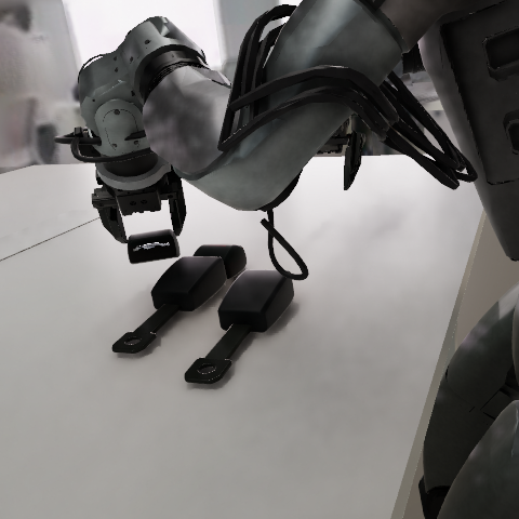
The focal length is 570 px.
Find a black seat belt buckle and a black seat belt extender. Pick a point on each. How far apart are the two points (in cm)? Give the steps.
Black seat belt buckle: pixel (249, 302), depth ≈ 49.7 cm
Black seat belt extender: pixel (165, 241), depth ≈ 58.5 cm
Difference in the image plane ≈ 11.1 cm
Depth difference = 58.5 - 49.7 = 8.8 cm
Total distance = √(difference in the image plane² + depth difference²) = √(11.1² + 8.8²) = 14.2 cm
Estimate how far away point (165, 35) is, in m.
0.425
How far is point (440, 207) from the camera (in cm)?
82.5
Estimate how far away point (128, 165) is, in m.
0.496
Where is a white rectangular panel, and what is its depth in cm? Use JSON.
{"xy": [11, 244], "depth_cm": 82.1}
